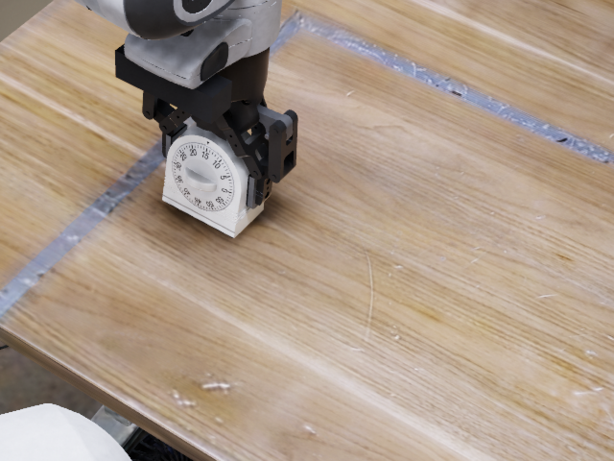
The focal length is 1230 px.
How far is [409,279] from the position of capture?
105.2 centimetres

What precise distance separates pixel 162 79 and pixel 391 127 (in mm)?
318

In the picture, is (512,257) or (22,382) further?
(22,382)

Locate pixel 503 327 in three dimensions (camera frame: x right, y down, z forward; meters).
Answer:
(0.163, 0.081, 1.024)

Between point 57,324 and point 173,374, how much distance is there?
107mm

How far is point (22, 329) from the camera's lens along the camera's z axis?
0.997 meters

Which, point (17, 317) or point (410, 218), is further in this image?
point (410, 218)

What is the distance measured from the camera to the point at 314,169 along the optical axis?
112.8cm

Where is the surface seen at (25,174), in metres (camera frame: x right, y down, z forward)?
(-0.253, -0.051, 1.106)

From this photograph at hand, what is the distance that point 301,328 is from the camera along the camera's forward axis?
1.013 meters

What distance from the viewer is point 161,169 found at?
1118mm

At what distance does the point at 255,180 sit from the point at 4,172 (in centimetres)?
24.3

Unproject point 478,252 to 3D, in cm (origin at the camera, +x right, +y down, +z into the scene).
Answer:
(15.0, 1.9, 107.5)

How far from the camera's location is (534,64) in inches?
48.69

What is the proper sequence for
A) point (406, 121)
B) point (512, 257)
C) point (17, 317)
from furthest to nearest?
point (406, 121)
point (512, 257)
point (17, 317)

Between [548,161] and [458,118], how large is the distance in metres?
0.097

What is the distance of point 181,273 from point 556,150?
379 mm

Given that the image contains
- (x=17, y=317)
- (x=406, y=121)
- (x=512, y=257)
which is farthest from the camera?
(x=406, y=121)

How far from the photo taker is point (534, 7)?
1.295 m

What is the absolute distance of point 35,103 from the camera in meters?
1.164

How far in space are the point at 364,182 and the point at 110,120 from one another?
0.808 feet

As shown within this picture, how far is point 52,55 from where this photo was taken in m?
1.208
